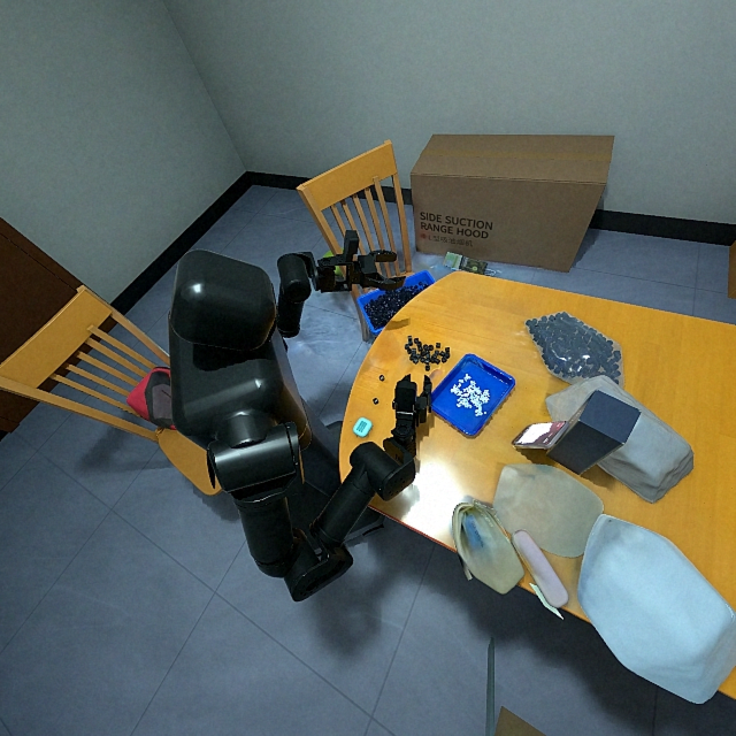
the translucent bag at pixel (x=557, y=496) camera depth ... 0.77 m.
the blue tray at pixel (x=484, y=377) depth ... 0.98 m.
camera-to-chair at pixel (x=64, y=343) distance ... 1.15 m.
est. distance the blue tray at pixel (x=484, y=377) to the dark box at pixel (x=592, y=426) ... 0.36 m.
